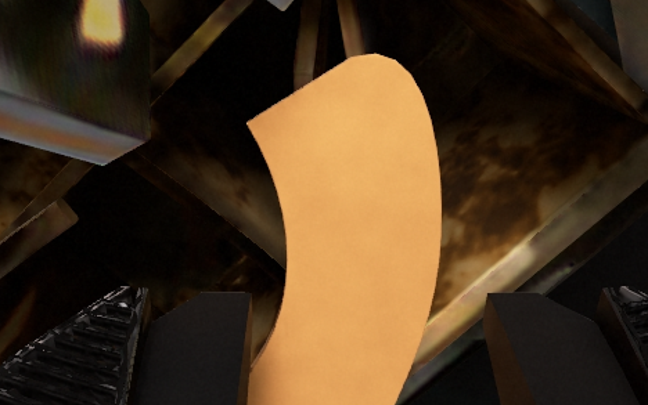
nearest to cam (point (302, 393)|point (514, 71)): Point (302, 393)
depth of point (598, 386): 11.1 cm
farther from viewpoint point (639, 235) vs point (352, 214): Point (639, 235)
